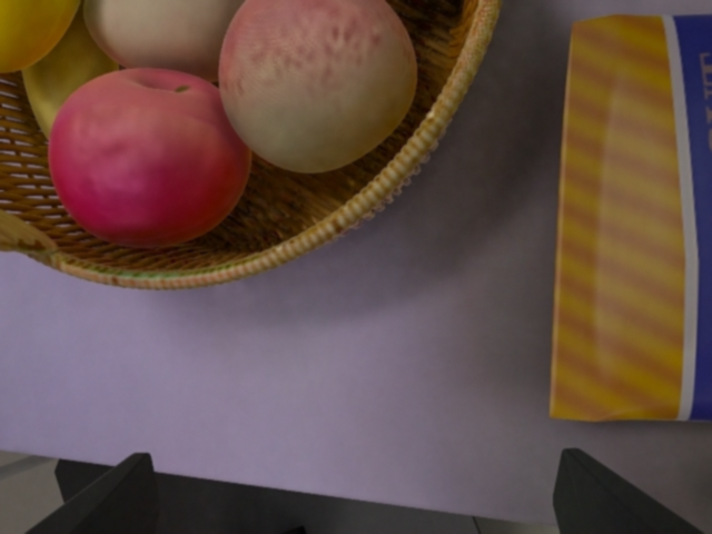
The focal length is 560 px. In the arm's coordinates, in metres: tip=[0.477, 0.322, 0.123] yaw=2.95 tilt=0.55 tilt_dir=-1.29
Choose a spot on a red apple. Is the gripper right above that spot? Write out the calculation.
Red apple: pixel (158, 180)
Where the gripper would land: (443, 364)
Gap right in the picture: about -0.095 m
Gap up in the picture: about 0.076 m
Picture right, in the arm's axes = (cos(yaw), sin(yaw)) = (cos(2.95), sin(2.95)) = (-0.982, 0.190)
Picture up, in the arm's axes = (-sin(yaw), cos(yaw)) = (-0.190, -0.982)
Move = gap right * picture right + gap up * picture up = -0.095 * (-0.982, 0.190) + 0.076 * (-0.190, -0.982) = (0.079, -0.093) m
Target = tip + move = (0.477, 0.322) + (0.079, -0.093) = (0.556, 0.229) m
Distance to move = sqrt(0.079^2 + (-0.093)^2) = 0.122 m
Lined up (within 0.02 m)? 0.122 >= 0.02, so no
